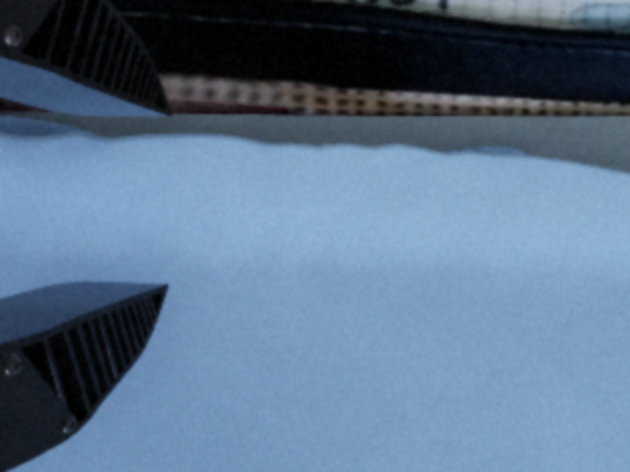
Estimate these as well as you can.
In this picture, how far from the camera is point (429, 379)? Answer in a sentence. The depth of point (429, 379) is 0.239 meters.
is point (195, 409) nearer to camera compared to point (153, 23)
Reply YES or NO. YES
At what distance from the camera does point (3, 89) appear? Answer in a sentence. In camera coordinates, point (3, 89) has a depth of 0.155 meters.
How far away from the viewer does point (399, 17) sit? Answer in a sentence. Point (399, 17) lies at roughly 0.284 meters from the camera.
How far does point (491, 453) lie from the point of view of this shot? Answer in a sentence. The range from the camera to point (491, 453) is 0.240 meters.
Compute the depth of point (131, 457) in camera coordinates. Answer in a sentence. In camera coordinates, point (131, 457) has a depth of 0.219 meters.
